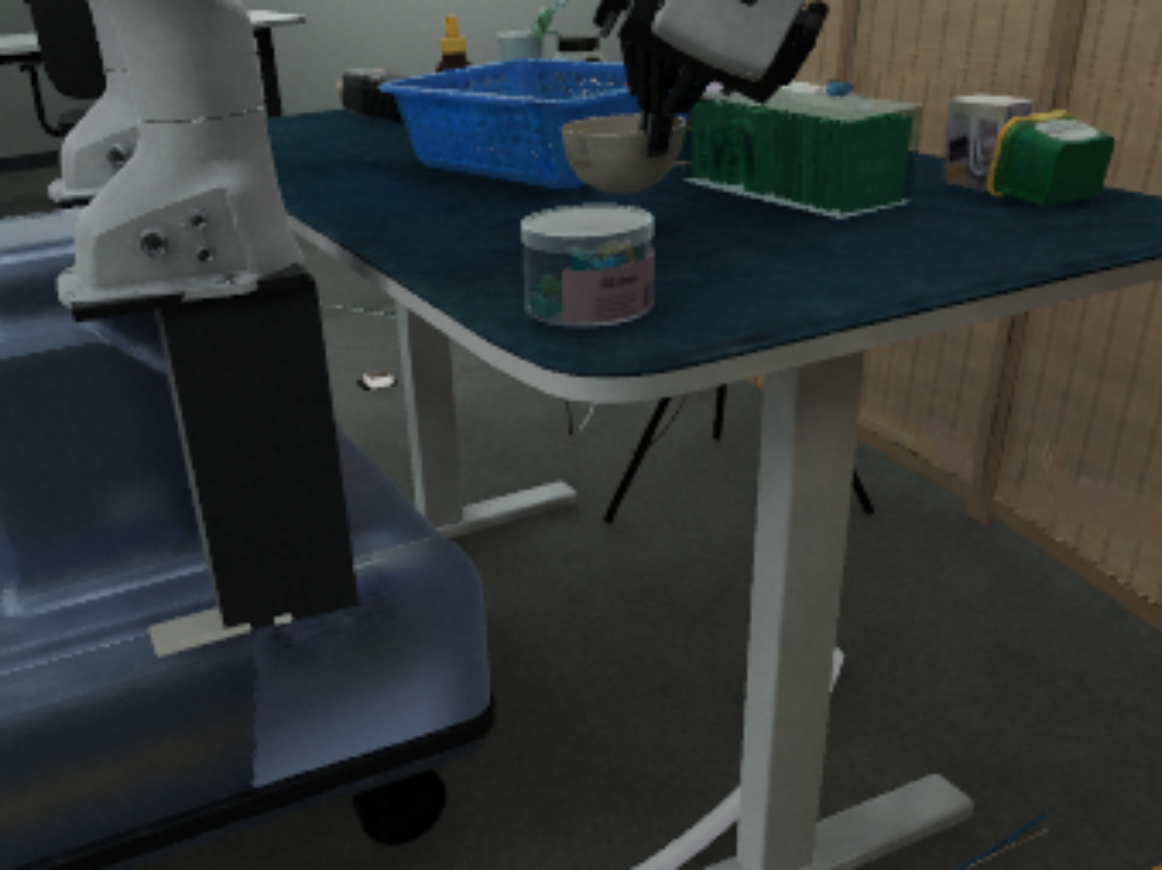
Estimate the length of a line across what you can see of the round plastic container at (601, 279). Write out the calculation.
Actual size ≈ 9.7 cm
Edges: (524, 282), (653, 282)
Apparent size = 653 − 524 = 129 px
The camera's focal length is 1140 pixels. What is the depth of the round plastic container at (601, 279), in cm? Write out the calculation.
Distance from the camera = focal length × actual size / apparent size = 1140 × 9.7 / 129 = 85.7 cm
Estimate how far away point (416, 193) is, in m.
1.325
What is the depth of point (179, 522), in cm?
130.2
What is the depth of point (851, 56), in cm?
219.3
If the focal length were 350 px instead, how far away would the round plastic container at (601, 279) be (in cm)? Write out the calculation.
Distance from the camera = focal length × actual size / apparent size = 350 × 9.7 / 129 = 26.3 cm
